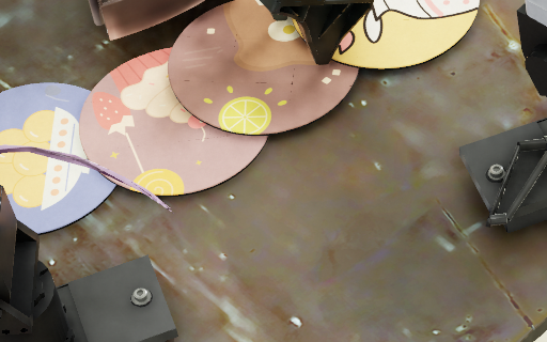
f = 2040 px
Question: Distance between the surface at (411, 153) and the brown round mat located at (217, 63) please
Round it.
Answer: Around 0.2 meters.

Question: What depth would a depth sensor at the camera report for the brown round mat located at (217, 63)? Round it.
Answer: Close to 1.7 meters.

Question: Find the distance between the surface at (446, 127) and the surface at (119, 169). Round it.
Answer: The distance is about 0.3 meters.

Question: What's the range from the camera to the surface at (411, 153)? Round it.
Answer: The depth is 1.6 meters.

